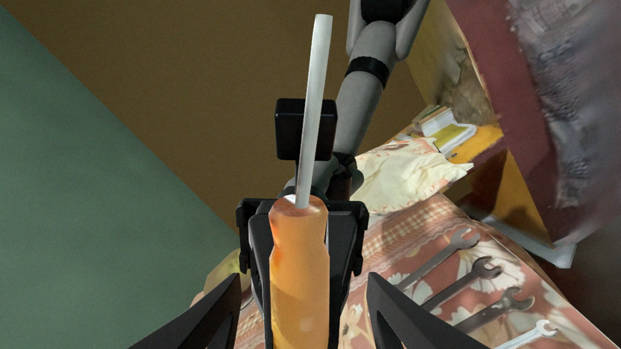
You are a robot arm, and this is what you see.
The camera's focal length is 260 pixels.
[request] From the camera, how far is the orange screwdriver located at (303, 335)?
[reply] 4.4 in.
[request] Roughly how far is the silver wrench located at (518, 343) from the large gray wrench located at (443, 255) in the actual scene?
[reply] I'd say 4.3 in.
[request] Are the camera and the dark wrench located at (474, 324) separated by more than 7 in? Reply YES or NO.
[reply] YES
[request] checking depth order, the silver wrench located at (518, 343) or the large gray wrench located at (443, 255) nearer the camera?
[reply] Looks like the silver wrench.
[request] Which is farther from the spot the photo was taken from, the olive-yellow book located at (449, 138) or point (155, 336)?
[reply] The olive-yellow book located at (449, 138) is farther.
